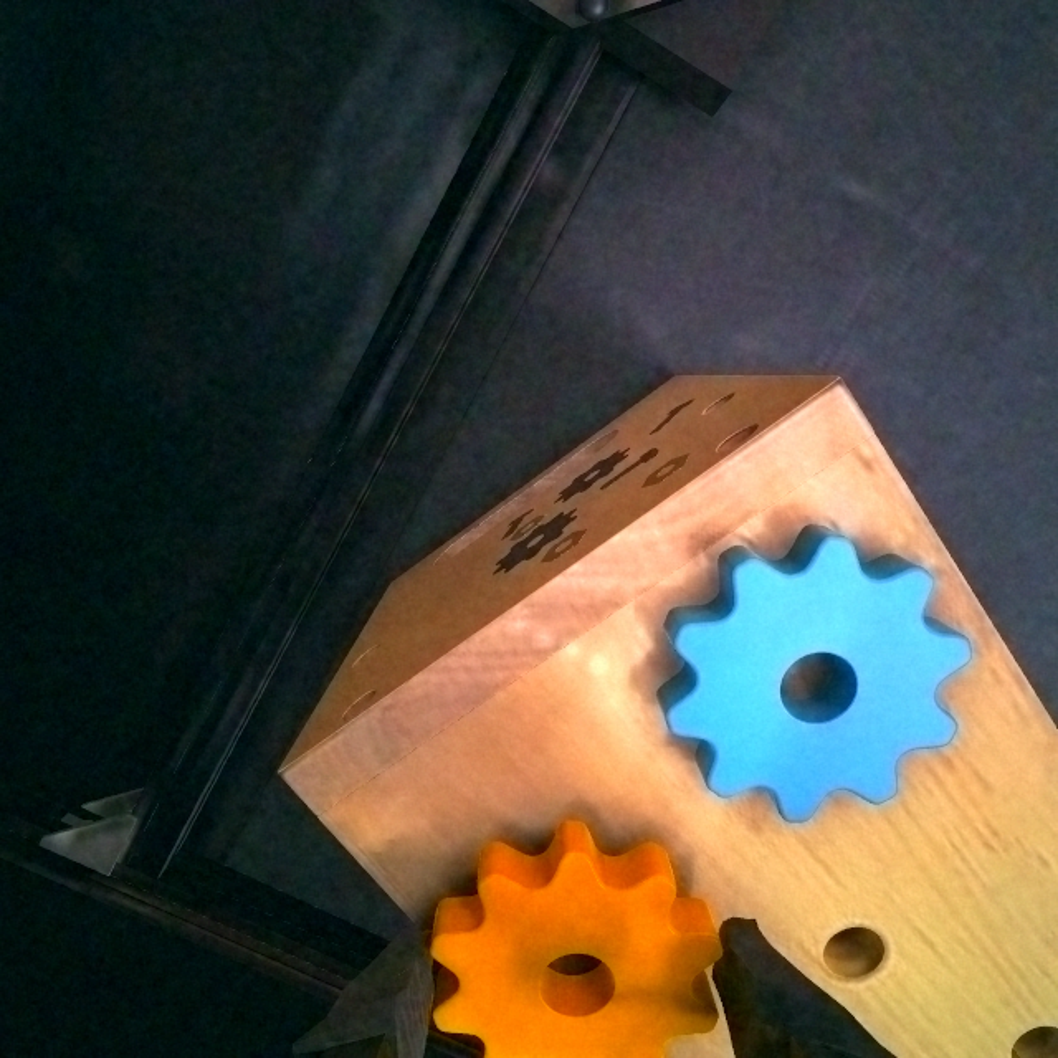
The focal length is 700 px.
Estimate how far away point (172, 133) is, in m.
0.226
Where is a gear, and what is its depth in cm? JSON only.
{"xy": [675, 996], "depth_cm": 12.6}
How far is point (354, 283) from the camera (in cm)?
23.7
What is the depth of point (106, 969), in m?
0.251
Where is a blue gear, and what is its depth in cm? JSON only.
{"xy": [876, 728], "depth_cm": 12.3}
